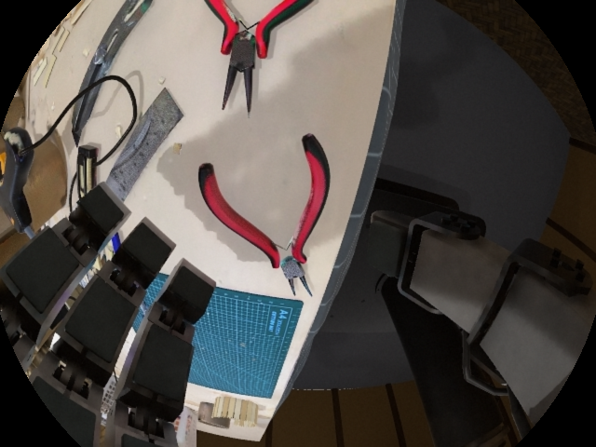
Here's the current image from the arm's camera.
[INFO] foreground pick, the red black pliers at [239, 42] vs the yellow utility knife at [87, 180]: The red black pliers
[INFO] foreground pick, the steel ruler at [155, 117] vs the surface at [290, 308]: The steel ruler at [155, 117]
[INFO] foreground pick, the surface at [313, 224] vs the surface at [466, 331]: The surface at [466, 331]
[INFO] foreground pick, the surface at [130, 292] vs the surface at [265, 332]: The surface at [130, 292]
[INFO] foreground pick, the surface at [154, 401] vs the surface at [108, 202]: The surface at [154, 401]
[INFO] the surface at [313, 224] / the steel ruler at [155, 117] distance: 13.2 centimetres
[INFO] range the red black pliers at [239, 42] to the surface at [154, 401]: 17.8 centimetres
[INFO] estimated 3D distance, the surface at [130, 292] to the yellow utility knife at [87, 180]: 12.3 centimetres
